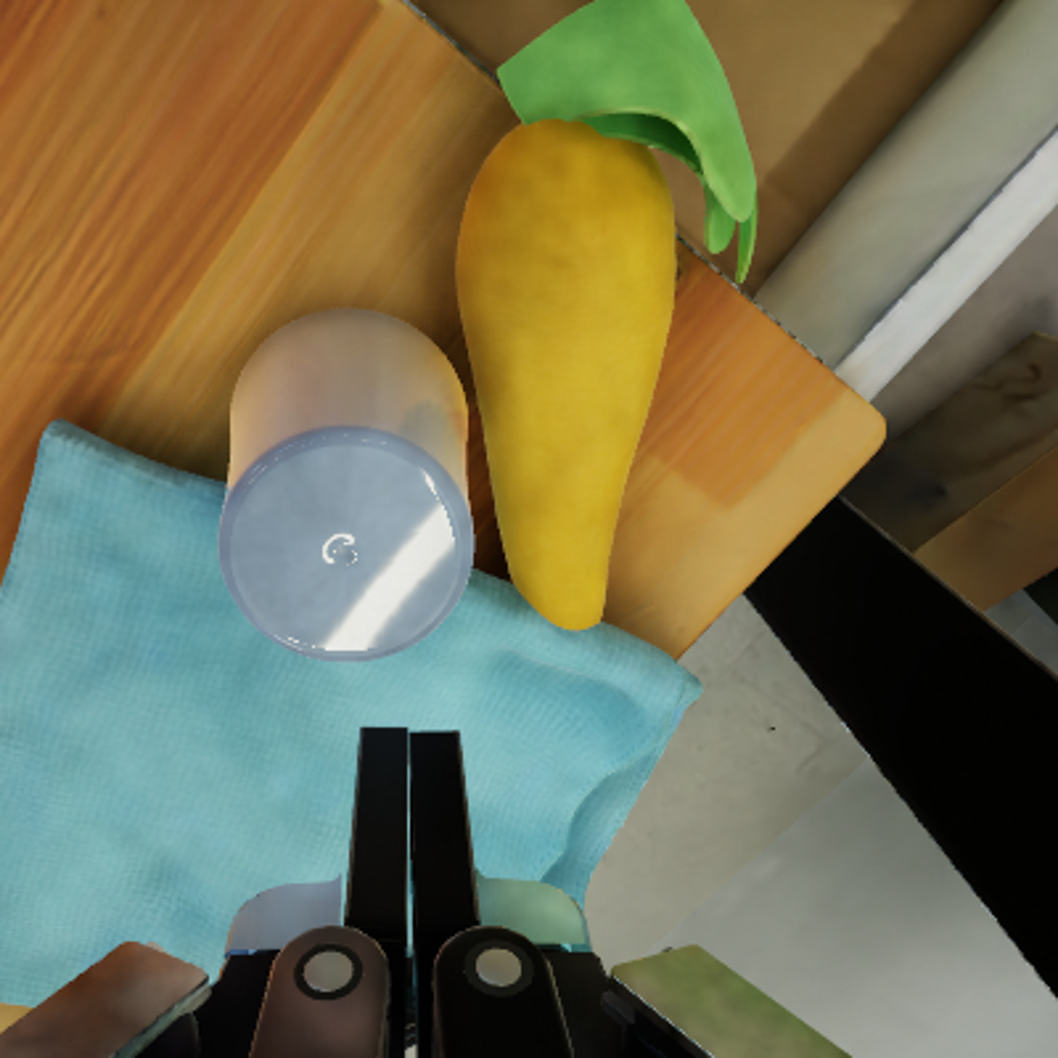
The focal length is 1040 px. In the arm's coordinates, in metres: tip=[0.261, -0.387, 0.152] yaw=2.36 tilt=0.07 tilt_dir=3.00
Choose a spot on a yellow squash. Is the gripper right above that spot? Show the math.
Yellow squash: pixel (593, 366)
Where the gripper would land: (395, 587)
Gap right in the image ≈ 0.033 m
Gap up in the image ≈ 0.050 m
Image right, in the arm's axes = (cos(yaw), sin(yaw)) = (cos(2.36), sin(2.36)) = (-0.710, 0.704)
Image up, in the arm's axes = (-sin(yaw), cos(yaw)) = (-0.704, -0.710)
Move = gap right × image right + gap up × image up = 0.033 × (-0.710, 0.704) + 0.050 × (-0.704, -0.710) = (-0.059, -0.012) m
New position = tip + move = (0.261, -0.387) + (-0.059, -0.012) = (0.202, -0.399) m
Length of the move = √((-0.059)² + (-0.012)²) = 0.060 m
Lined up (within 0.02 m)? 0.060 ≥ 0.02, so no
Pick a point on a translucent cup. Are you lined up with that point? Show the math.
Translucent cup: pixel (350, 403)
Where the gripper would land: (395, 587)
Gap right in the image ≈ -0.008 m
Gap up in the image ≈ 0.049 m
Image right, in the arm's axes = (cos(yaw), sin(yaw)) = (cos(2.36), sin(2.36)) = (-0.710, 0.704)
Image up, in the arm's axes = (-sin(yaw), cos(yaw)) = (-0.704, -0.710)
Move = gap right × image right + gap up × image up = -0.008 × (-0.710, 0.704) + 0.049 × (-0.704, -0.710) = (-0.029, -0.040) m
New position = tip + move = (0.261, -0.387) + (-0.029, -0.040) = (0.232, -0.427) m
Length of the move = √((-0.029)² + (-0.040)²) = 0.049 m
Lined up (within 0.02 m)? 0.049 ≥ 0.02, so no
